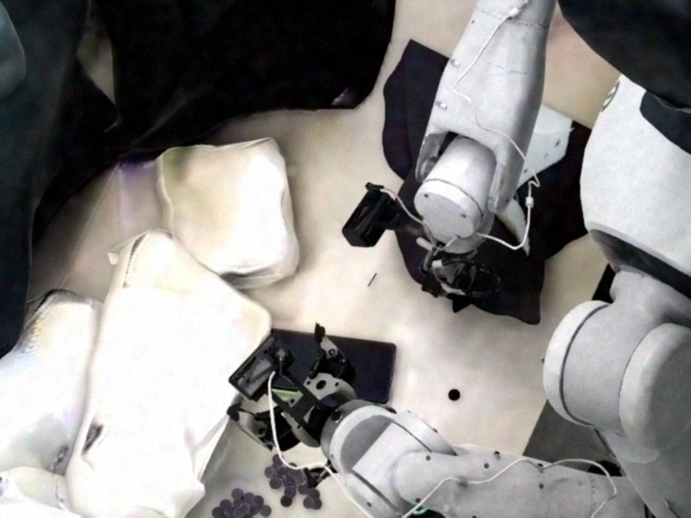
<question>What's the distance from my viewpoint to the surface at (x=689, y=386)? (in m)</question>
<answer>1.75 m</answer>
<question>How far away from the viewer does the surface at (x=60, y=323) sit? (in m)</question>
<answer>2.35 m</answer>
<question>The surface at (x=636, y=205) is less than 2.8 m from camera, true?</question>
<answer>yes</answer>
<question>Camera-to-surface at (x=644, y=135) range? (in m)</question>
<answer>1.77 m</answer>
